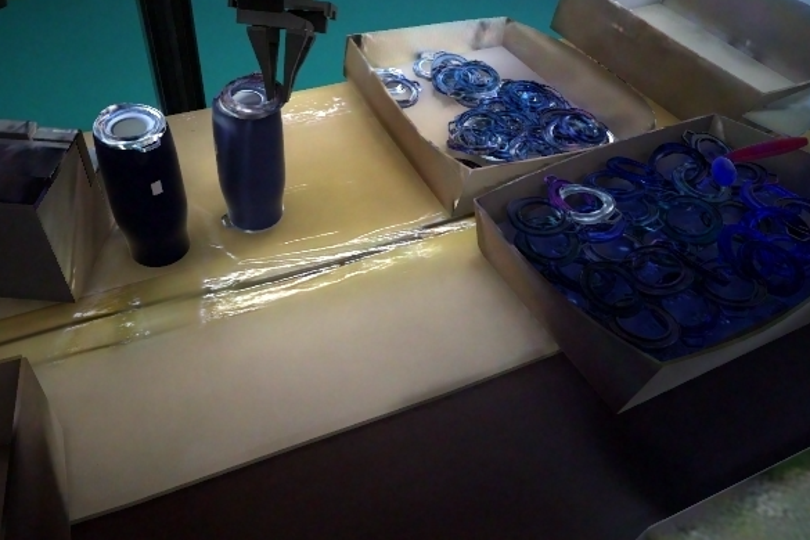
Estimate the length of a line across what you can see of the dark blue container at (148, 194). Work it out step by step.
Actual span ≈ 7.9 cm
Edges: (109, 203), (183, 186)
Apparent span = √((183 - 109)² + (203 - 186)²) = 76 px
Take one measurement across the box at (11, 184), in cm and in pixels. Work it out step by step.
Actual span ≈ 19.3 cm
Edges: (3, 297), (17, 120)
Apparent span = √((17 - 3)² + (297 - 120)²) = 178 px
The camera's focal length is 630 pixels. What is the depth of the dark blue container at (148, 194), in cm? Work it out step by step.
Depth = focal length × actual span / apparent span = 630 × 7.9 / 76 = 65.5 cm
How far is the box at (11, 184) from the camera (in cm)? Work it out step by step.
Depth = focal length × actual span / apparent span = 630 × 19.3 / 178 = 68.3 cm
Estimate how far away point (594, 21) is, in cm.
108.3
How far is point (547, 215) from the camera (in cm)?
75.5
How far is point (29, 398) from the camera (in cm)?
52.2
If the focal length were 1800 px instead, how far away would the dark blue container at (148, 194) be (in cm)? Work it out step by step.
Depth = focal length × actual span / apparent span = 1800 × 7.9 / 76 = 187.1 cm
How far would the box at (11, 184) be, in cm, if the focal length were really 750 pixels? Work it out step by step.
Depth = focal length × actual span / apparent span = 750 × 19.3 / 178 = 81.3 cm
